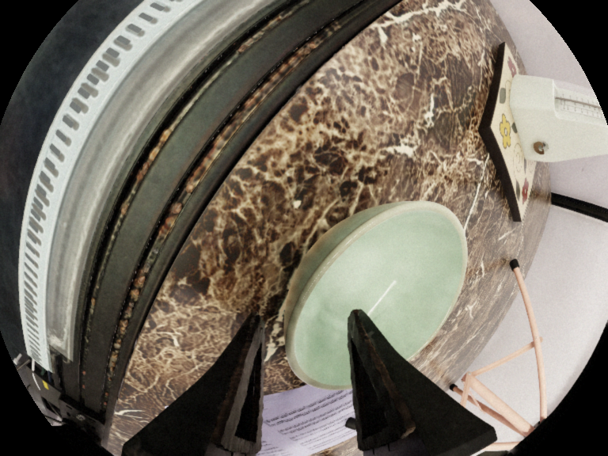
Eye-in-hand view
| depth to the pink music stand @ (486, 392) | 202 millimeters |
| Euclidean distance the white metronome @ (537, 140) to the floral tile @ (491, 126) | 115 millimeters |
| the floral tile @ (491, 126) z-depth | 151 millimeters |
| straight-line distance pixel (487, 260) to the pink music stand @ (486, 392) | 233 millimeters |
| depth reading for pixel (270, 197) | 125 millimeters |
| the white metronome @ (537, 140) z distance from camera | 155 millimeters |
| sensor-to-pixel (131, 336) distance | 116 millimeters |
